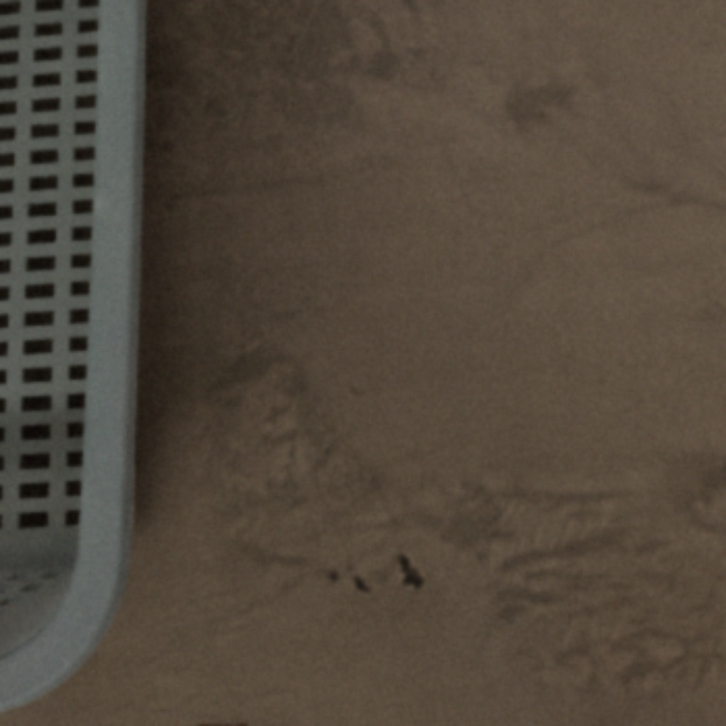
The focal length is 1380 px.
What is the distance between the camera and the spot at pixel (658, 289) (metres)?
Approximately 0.449 metres.

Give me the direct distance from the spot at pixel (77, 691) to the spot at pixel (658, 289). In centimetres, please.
Approximately 22.9 centimetres.

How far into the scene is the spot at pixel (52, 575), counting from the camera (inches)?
Approximately 18.1 inches.

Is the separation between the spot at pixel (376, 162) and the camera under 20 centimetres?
No.

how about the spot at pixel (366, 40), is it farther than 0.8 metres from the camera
No.

